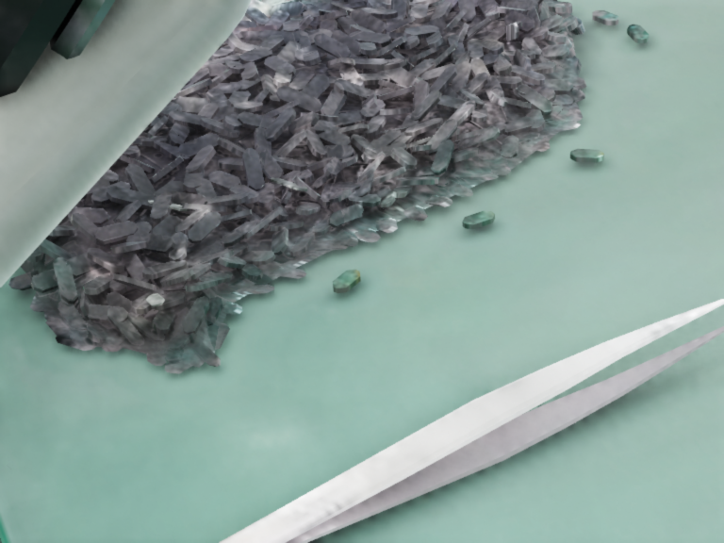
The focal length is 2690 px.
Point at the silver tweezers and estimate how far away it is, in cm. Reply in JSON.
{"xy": [453, 438], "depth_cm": 46.5}
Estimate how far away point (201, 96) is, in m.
0.57
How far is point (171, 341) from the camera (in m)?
0.51
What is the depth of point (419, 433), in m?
0.47
